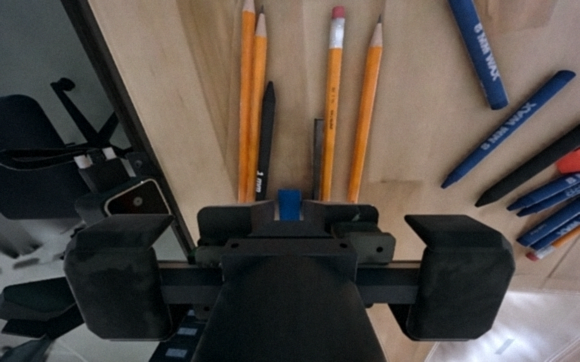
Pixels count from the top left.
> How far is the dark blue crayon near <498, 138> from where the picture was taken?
12.5 cm
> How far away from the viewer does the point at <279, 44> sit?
12.1 cm
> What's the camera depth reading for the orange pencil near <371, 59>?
11.3 cm
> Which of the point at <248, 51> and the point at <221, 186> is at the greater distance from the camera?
The point at <221, 186>
